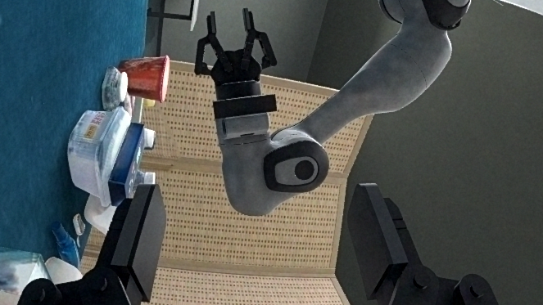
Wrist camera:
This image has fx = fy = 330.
Right now, the white tub located at x=83, y=150 is 443 millimetres from the gripper tips.
The approach-axis offset between the TCP and the surface at x=124, y=183 is 280 millimetres.
The side-to-side move that centers the gripper on the surface at x=124, y=183 is 198 millimetres to the left.
To grasp the surface at x=26, y=276, the jaws have to slide left.
